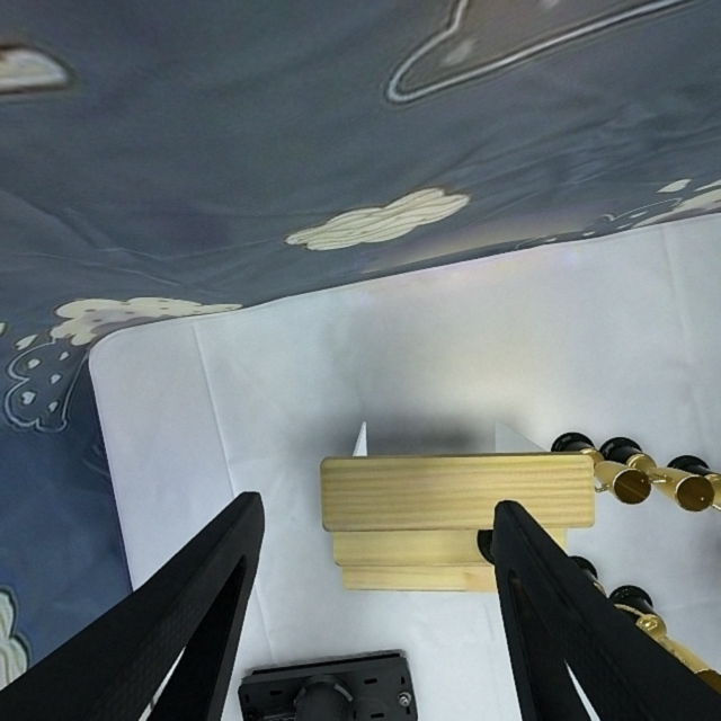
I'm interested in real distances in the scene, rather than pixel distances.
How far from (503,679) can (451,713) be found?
7.4 centimetres

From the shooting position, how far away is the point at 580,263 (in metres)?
0.387

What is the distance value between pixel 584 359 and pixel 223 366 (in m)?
0.411

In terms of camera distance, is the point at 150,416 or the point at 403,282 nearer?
the point at 403,282

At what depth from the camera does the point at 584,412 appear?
1.287ft

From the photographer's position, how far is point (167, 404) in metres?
0.427

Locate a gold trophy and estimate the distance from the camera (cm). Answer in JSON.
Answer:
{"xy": [632, 484], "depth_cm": 31.6}

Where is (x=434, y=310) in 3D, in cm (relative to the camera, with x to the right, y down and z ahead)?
(8.4, -5.7, 40.0)

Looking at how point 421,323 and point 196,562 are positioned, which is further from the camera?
point 421,323

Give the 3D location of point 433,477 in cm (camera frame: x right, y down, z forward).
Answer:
(5.4, 8.6, 26.2)

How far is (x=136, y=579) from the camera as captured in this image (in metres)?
0.437

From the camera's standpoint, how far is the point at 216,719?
0.244 ft

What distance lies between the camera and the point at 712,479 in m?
0.350

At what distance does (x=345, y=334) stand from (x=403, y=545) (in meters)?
0.224

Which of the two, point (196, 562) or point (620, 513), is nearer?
point (196, 562)

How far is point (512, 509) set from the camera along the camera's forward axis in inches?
3.42

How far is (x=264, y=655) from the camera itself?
0.428 meters

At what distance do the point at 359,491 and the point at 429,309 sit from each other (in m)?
0.221
